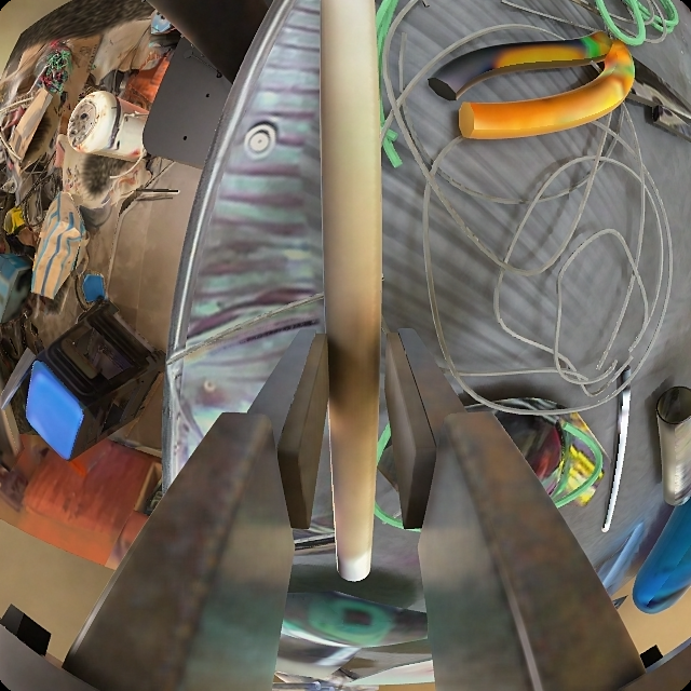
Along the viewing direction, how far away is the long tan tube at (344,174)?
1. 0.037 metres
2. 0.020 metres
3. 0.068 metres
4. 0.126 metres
3.
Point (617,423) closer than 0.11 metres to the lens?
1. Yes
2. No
2.
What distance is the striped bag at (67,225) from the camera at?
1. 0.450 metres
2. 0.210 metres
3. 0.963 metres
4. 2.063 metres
3.
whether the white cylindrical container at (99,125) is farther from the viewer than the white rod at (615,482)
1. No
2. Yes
2.
